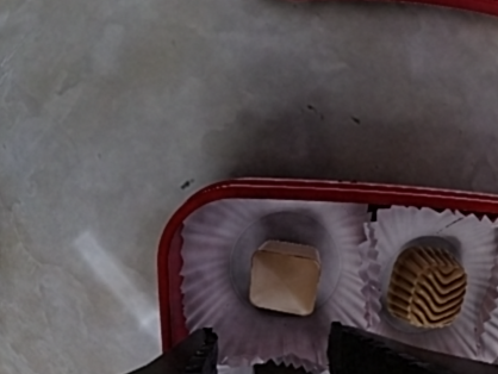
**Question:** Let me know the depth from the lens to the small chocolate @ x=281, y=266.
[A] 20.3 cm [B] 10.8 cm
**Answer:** B

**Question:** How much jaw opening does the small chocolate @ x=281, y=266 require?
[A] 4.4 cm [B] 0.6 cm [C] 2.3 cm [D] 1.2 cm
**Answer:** C

